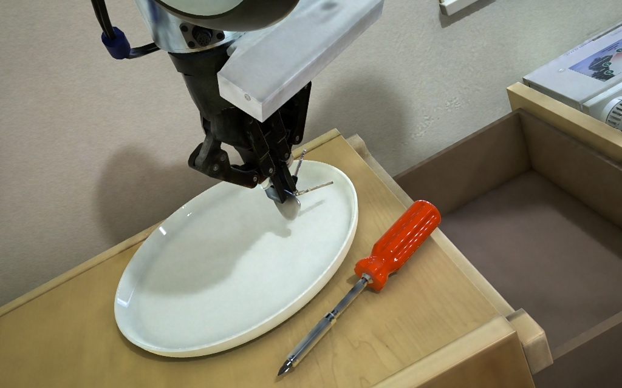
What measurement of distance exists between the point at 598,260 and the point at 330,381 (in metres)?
0.365

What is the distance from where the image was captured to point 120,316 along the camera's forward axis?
55.7cm

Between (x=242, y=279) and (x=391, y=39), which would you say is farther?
(x=391, y=39)

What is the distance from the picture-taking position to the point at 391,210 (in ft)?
1.799

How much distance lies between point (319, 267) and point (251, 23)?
28.4 cm

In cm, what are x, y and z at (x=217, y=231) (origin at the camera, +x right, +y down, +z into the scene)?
(-10.1, 4.1, 63.2)

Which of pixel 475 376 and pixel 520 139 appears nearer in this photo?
pixel 475 376

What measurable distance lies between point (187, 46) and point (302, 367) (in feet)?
0.810

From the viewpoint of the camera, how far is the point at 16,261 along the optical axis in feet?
2.599

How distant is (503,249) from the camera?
69.2cm

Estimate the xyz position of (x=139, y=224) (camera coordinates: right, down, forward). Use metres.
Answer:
(-0.241, 0.043, 0.818)

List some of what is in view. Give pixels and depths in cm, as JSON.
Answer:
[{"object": "orange screwdriver", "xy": [385, 259], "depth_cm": 46.1}, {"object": "keys", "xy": [287, 207], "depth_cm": 53.8}]

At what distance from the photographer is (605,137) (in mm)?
601

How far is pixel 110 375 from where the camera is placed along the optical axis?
523 mm

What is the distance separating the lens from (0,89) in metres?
0.693

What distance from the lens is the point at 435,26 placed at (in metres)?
0.812

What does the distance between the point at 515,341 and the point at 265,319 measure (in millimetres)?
189

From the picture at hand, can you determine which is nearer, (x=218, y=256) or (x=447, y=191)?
(x=218, y=256)
